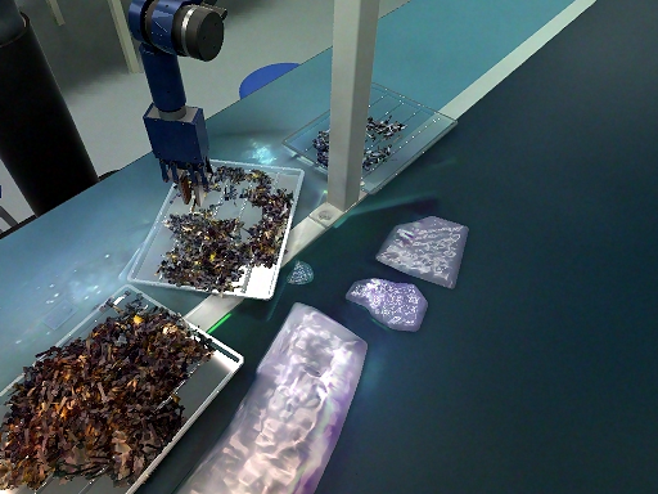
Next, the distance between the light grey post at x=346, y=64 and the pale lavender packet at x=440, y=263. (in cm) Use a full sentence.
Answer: The light grey post at x=346, y=64 and the pale lavender packet at x=440, y=263 are 35.7 centimetres apart.
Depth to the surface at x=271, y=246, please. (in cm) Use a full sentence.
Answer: The distance from the camera to the surface at x=271, y=246 comes out to 84.5 centimetres.
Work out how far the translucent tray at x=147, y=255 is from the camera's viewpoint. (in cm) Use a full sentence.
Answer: The distance from the camera to the translucent tray at x=147, y=255 is 85.4 centimetres.
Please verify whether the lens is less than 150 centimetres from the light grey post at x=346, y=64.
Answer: yes
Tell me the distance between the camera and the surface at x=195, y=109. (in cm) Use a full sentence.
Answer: The surface at x=195, y=109 is at a depth of 78.1 centimetres.
